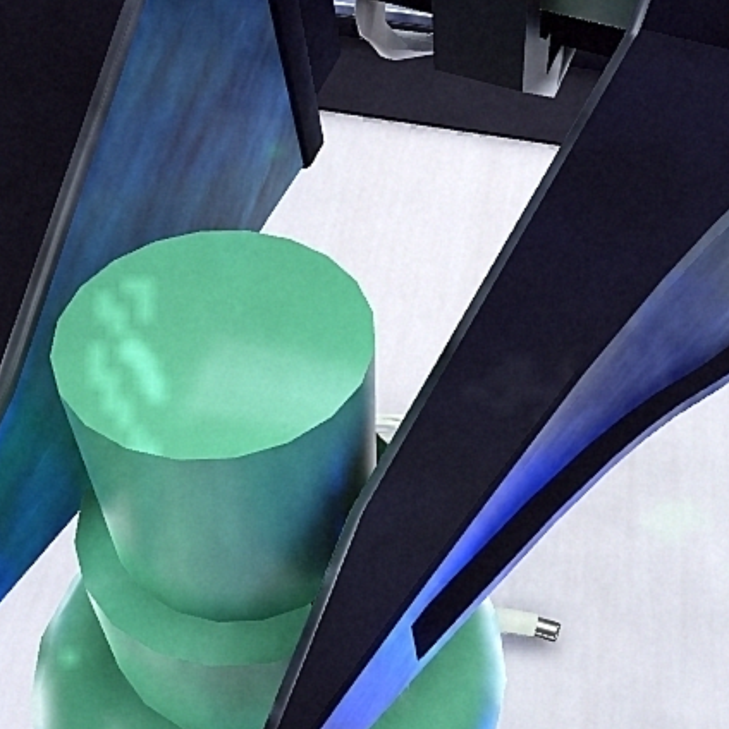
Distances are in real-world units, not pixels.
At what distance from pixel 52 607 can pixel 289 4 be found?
23.9cm

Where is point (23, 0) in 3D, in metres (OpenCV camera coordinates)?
(-0.026, -0.028, 0.084)

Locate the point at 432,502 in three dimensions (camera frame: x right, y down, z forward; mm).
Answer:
(4, 9, 65)

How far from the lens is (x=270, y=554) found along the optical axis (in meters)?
0.071

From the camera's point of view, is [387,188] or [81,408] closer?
[81,408]

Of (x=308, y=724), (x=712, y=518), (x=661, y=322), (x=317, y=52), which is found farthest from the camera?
(x=712, y=518)

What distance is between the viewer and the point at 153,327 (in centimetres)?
6.8

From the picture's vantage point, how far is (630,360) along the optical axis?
8.4cm

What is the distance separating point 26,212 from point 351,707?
0.042 metres

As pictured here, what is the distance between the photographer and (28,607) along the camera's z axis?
1.008 feet

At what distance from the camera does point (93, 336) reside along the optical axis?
69mm

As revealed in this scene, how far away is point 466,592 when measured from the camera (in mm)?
79

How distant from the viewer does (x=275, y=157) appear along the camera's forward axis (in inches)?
4.72

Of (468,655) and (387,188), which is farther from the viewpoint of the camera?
(387,188)

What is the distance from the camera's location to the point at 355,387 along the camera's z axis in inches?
2.60

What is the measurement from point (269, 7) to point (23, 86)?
0.036 meters
